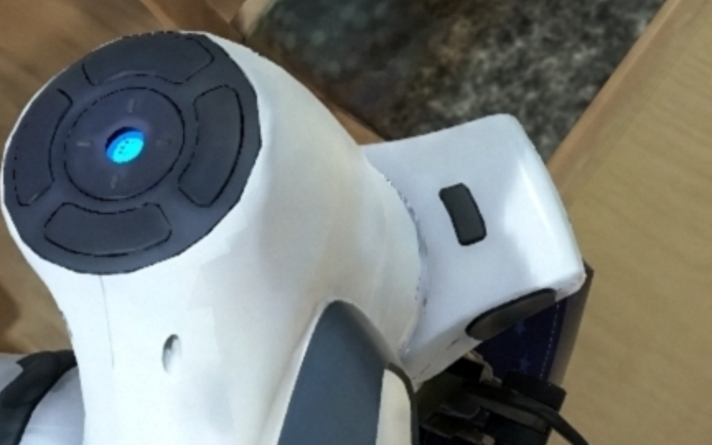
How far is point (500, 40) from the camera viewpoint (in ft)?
4.326

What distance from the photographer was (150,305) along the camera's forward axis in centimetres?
39.6

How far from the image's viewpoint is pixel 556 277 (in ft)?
1.719

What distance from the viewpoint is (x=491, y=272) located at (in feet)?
1.719

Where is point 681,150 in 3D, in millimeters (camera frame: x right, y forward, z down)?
(176, 894, -39)

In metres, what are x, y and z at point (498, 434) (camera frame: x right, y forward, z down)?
(0.054, 0.621, 0.080)

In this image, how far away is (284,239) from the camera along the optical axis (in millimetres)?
410

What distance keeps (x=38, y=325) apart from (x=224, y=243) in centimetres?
149.0

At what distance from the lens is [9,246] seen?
1.886 meters

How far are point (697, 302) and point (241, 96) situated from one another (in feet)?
1.674

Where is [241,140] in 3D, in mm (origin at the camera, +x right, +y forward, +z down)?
(-28, 403, -20)

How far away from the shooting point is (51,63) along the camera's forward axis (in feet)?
6.382

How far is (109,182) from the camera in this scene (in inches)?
15.81

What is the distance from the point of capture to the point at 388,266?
1.613ft
